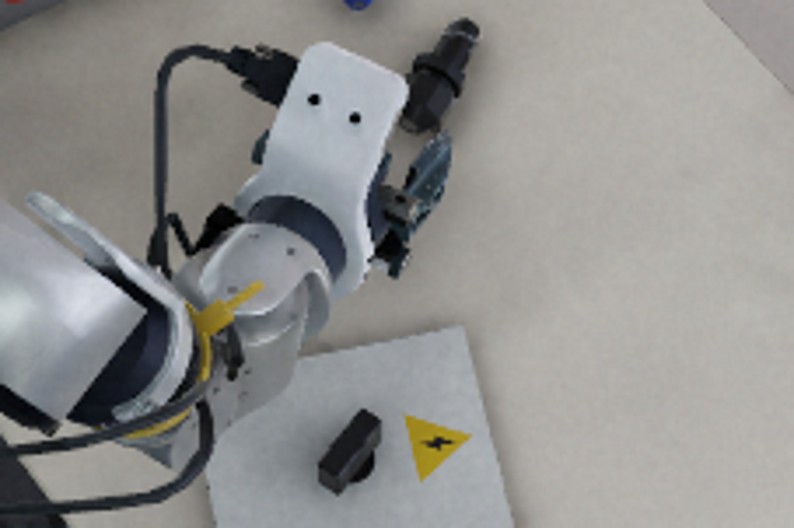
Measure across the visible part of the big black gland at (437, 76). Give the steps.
True size ≈ 6.5 cm
Endpoints: (405, 131), (471, 21)
Size in pixels = √((471 − 405)² + (131 − 21)²) = 128 px
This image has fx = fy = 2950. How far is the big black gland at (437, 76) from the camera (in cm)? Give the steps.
Depth = focal length × true size / size in pixels = 2950 × 6.5 / 128 = 149.8 cm
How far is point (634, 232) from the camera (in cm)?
139.4
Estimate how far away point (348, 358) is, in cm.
134.2
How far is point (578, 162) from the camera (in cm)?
141.2
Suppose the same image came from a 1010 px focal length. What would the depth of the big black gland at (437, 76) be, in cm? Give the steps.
Depth = focal length × true size / size in pixels = 1010 × 6.5 / 128 = 51.3 cm
